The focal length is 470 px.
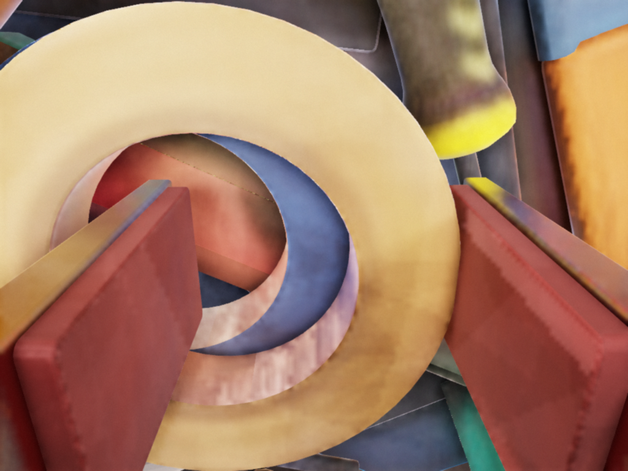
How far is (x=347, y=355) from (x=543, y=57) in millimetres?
74

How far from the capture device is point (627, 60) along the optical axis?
0.09 meters

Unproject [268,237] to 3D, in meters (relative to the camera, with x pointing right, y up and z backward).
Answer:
(-0.009, 0.000, -0.094)

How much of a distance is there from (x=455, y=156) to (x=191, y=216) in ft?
0.16

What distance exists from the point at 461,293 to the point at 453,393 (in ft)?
0.26

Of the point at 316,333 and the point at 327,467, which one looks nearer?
the point at 316,333

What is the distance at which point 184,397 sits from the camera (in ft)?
0.25

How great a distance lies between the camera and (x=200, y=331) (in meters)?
0.09

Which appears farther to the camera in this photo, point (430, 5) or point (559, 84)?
point (559, 84)

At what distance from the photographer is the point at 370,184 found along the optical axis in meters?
0.06

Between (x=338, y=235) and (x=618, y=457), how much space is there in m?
0.05

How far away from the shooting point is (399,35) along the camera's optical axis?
0.08m

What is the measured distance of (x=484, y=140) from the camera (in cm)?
7.9

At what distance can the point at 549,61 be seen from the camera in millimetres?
97

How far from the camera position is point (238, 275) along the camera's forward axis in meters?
0.10

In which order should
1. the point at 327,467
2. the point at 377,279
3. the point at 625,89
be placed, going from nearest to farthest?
the point at 377,279
the point at 625,89
the point at 327,467

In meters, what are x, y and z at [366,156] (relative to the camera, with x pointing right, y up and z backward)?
(0.007, 0.010, -0.060)
